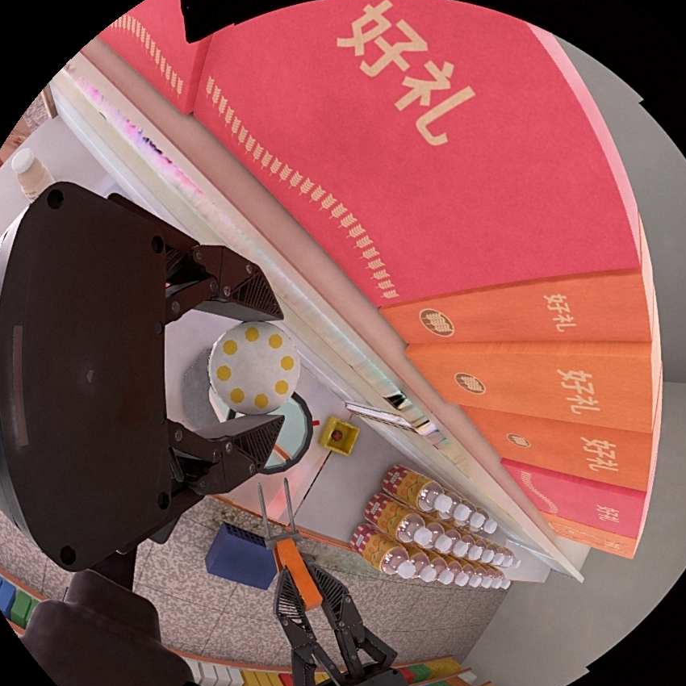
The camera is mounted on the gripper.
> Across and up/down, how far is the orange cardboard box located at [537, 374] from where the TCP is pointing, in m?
right 0.233 metres and down 0.008 metres
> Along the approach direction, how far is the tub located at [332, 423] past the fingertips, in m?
0.383 metres
